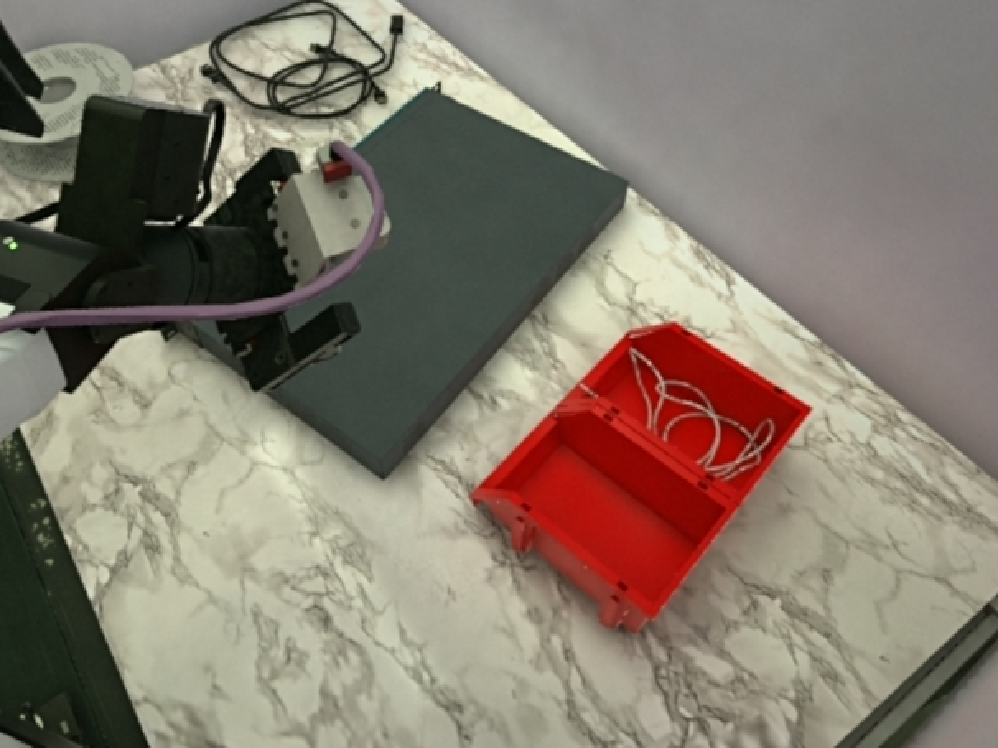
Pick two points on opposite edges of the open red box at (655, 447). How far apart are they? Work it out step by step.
True size ~ 24.3 cm
Endpoints: (554, 566), (732, 357)
Size in the image = sqrt((732 - 554)**2 + (566 - 357)**2) = 275 px
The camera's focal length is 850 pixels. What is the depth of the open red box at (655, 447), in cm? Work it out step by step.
Depth = focal length * true size / size in the image = 850 * 24.3 / 275 = 75.1 cm
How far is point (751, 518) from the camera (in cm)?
74.7
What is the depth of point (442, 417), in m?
0.825
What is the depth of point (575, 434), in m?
0.771
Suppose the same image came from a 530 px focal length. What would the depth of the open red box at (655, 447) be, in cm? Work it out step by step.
Depth = focal length * true size / size in the image = 530 * 24.3 / 275 = 46.8 cm
